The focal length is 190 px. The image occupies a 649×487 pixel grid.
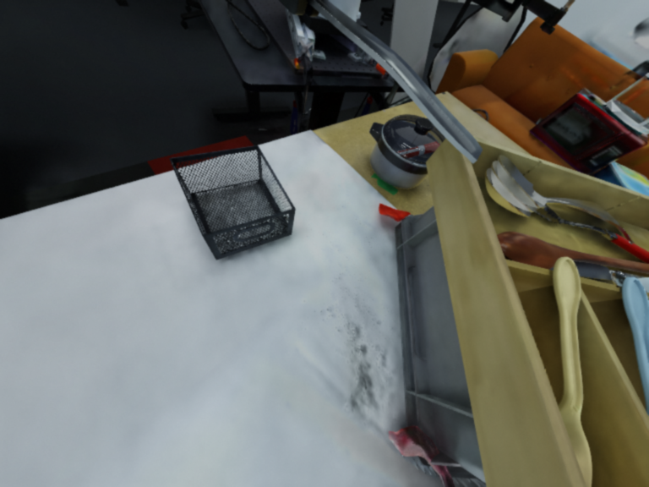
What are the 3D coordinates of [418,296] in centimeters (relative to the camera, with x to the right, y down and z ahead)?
(12.6, 7.1, 25.8)

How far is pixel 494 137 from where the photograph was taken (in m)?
0.583

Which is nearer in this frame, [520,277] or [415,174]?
[520,277]

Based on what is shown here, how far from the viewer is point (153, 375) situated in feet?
0.590

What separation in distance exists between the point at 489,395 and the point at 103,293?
1.118 ft

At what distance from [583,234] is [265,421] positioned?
40.8 centimetres

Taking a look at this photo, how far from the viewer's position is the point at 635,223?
271 mm

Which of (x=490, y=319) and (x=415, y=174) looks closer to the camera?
(x=490, y=319)

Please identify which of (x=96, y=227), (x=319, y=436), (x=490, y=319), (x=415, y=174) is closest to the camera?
(x=490, y=319)

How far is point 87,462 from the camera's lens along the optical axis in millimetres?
149

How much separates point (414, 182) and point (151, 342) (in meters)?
0.438

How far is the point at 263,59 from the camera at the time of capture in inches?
18.21

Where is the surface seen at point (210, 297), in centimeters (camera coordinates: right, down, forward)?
(-13.0, 6.1, 22.0)

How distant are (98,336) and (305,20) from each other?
2.373ft

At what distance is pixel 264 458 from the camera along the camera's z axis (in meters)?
0.164

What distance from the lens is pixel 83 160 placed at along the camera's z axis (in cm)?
101.8

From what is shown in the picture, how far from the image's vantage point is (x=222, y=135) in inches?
51.95
